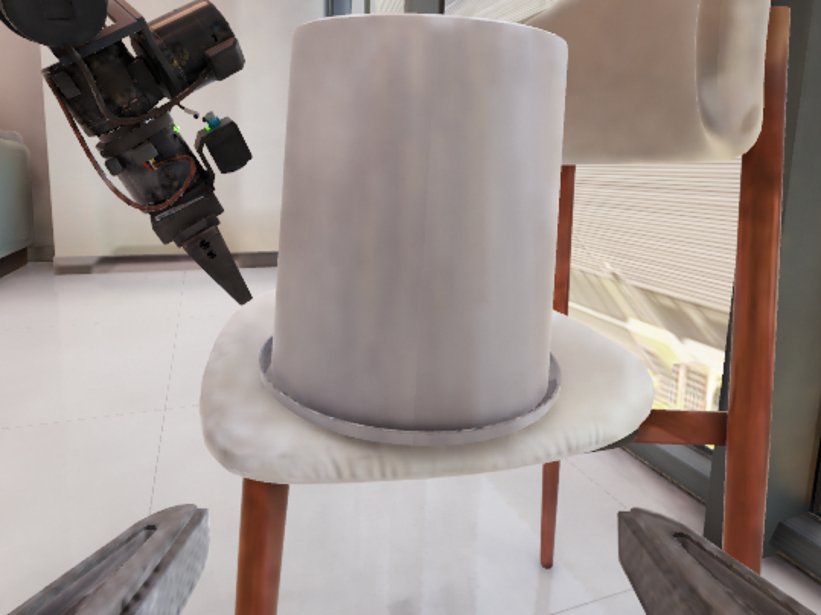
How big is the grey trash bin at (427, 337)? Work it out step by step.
True size ≈ 23.7 cm
Opposite edges: (409, 444), (417, 13)
Size in pixels = √((417 − 409)² + (444 − 13)²) = 431 px
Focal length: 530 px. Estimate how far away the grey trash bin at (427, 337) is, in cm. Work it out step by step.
Distance from the camera = focal length × true size / size in pixels = 530 × 23.7 / 431 = 29.1 cm
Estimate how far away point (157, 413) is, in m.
1.251
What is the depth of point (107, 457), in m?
1.059
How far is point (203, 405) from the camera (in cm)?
36.8
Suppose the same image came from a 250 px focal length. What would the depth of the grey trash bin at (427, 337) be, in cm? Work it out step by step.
Distance from the camera = focal length × true size / size in pixels = 250 × 23.7 / 431 = 13.7 cm
